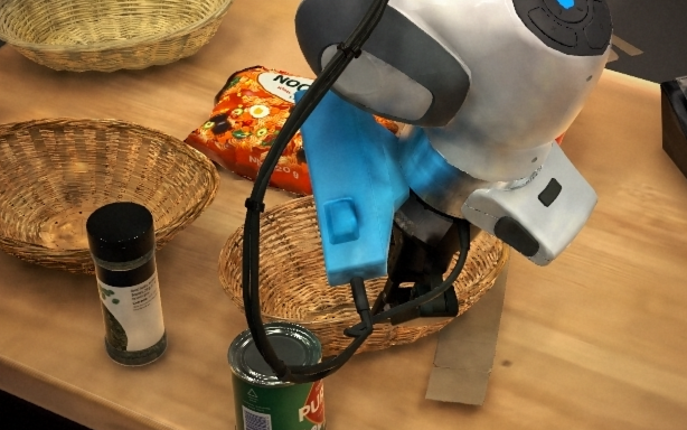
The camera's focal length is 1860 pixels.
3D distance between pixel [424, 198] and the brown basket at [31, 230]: 1.7 feet
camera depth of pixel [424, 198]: 3.8 feet
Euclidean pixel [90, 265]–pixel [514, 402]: 1.2 feet
